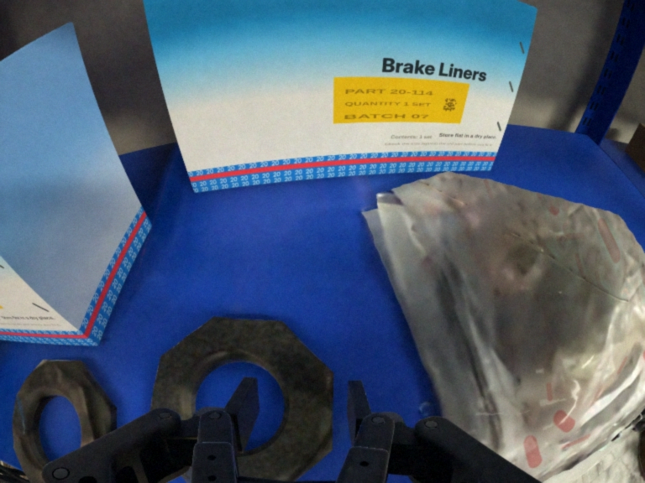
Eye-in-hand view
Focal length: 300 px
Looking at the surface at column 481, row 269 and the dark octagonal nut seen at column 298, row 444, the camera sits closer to the dark octagonal nut seen at column 298, row 444.
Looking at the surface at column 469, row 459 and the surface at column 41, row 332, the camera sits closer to the surface at column 469, row 459.
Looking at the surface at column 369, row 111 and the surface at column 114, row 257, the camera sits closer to the surface at column 114, row 257.
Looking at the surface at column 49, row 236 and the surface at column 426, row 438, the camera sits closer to the surface at column 426, row 438.
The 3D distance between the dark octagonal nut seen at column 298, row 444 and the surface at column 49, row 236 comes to 7.7 in.
